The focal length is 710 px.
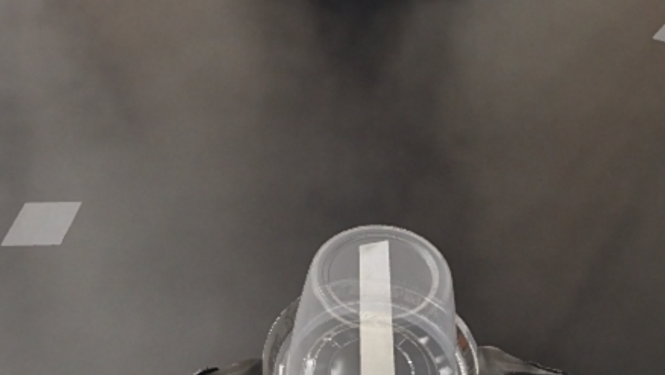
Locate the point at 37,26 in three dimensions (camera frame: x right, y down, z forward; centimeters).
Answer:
(-14.6, -7.9, 35.3)

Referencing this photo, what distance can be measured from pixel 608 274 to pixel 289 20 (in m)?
0.207

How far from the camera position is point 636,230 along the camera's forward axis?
0.738 ft

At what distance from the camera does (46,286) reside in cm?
21.2

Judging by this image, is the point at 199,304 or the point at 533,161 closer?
the point at 199,304

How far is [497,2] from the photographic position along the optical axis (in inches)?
14.34

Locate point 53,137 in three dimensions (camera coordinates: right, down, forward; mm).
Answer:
(-107, -19, 275)

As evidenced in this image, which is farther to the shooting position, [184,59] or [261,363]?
[184,59]

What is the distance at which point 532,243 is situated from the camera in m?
0.221

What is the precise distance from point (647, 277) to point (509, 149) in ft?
0.238

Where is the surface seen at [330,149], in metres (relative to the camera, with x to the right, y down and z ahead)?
(-0.001, -0.014, 0.264)

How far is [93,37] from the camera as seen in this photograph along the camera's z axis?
342 mm

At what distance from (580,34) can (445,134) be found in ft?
0.365

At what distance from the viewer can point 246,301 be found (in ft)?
0.673

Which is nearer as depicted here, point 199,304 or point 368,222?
point 199,304

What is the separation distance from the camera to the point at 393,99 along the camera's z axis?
291 millimetres

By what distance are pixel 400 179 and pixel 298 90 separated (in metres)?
0.074

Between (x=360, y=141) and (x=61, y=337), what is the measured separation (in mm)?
126

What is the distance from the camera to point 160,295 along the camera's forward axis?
0.208m

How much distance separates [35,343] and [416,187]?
5.07 inches

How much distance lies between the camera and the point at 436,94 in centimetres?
29.3

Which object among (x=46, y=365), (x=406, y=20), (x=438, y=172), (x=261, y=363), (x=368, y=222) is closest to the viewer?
(x=261, y=363)

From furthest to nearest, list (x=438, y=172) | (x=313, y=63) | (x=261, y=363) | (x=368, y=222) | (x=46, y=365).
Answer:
(x=313, y=63), (x=438, y=172), (x=368, y=222), (x=46, y=365), (x=261, y=363)
